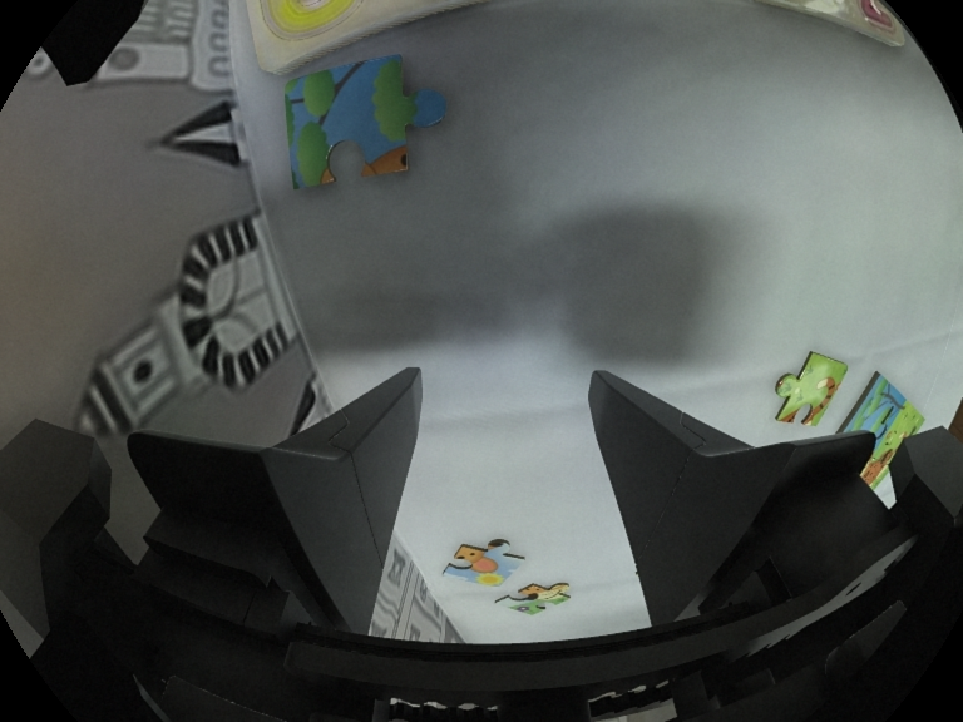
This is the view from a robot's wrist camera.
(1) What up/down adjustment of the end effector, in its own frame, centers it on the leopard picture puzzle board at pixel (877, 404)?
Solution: 3.3 centimeters down
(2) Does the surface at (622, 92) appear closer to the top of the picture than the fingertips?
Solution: Yes
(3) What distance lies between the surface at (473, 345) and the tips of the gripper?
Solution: Roughly 3.3 centimeters
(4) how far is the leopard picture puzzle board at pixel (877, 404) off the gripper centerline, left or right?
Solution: 25.0 centimeters to the right
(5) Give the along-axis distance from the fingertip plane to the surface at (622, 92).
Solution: Roughly 2.5 centimeters
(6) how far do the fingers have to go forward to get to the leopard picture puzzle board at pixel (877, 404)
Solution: Roughly 1.8 centimeters
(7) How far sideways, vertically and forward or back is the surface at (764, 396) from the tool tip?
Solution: 13.1 centimeters to the right, 2.5 centimeters down, 2.6 centimeters forward
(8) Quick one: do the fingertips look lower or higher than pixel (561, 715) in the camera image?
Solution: Higher
